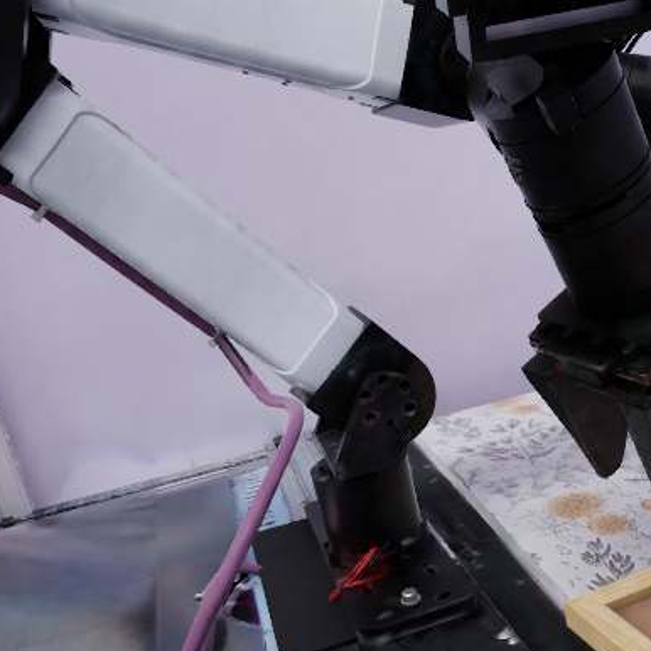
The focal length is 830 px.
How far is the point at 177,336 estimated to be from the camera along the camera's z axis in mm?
810

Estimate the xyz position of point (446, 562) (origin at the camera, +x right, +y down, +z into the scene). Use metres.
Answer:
(0.072, 0.143, 0.485)

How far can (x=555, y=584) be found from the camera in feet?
1.512

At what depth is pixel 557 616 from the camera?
450 millimetres

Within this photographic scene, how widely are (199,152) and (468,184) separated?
0.254 m

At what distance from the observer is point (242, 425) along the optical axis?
32.80 inches

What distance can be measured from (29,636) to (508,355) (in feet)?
1.745

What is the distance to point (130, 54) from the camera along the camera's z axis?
2.524 ft

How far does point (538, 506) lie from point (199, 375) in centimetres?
37.8

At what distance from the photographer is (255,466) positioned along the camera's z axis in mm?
783

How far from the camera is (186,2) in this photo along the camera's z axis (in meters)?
0.447

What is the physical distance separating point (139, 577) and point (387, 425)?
0.235 m

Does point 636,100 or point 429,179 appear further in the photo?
point 429,179

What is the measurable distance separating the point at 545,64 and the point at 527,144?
29 millimetres

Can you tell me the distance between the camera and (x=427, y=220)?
32.79 inches

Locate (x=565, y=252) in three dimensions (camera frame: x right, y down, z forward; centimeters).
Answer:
(10.6, -3.2, 36.3)

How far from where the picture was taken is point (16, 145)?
43.8 cm

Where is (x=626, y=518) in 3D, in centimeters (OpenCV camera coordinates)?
(19.8, 12.6, 51.8)

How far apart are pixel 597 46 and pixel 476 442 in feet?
1.396
